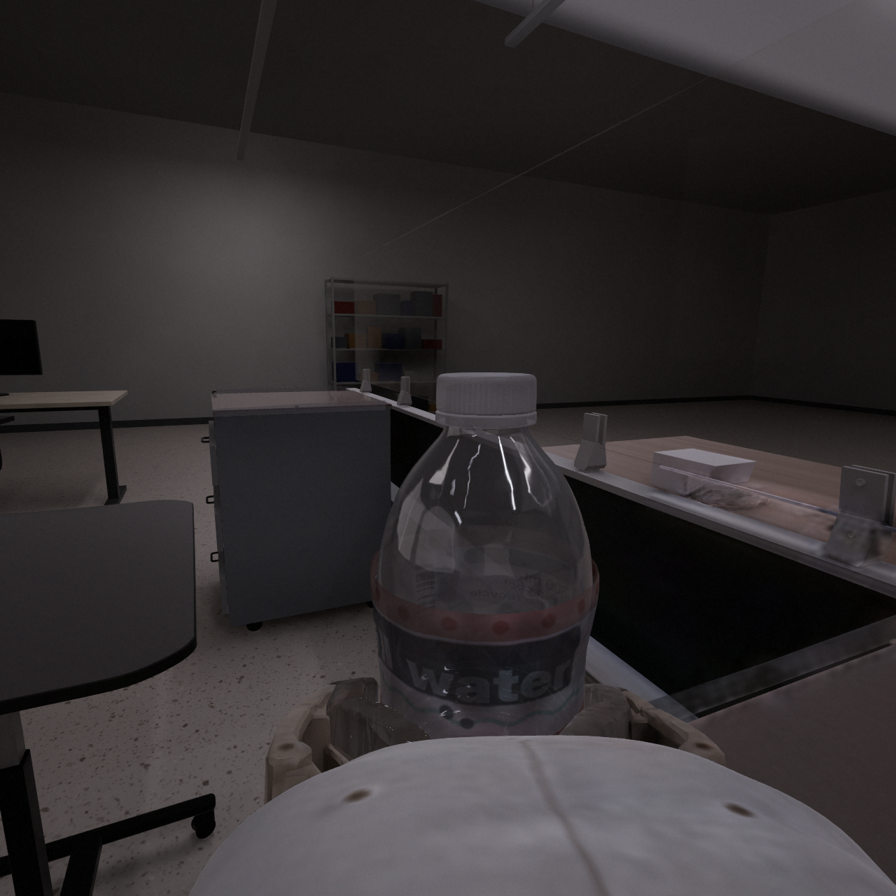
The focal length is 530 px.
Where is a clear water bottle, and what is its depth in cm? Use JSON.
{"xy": [442, 612], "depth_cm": 13.1}
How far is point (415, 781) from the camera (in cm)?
6.1
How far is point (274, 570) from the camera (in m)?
1.99
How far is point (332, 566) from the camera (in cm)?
208.3
